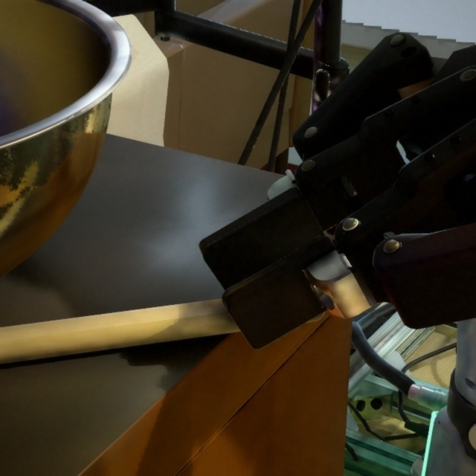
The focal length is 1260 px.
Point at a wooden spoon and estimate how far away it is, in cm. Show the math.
Pixel: (54, 341)
Edges: (115, 312), (120, 347)
Apparent size = sqrt((120 - 115)**2 + (347 - 312)**2) = 35 px
True size ~ 1.1 cm
Distance from the camera = focal length * true size / apparent size = 1260 * 1.1 / 35 = 39.6 cm
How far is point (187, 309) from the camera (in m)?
0.394
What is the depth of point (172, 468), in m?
0.388
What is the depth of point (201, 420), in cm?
39.8
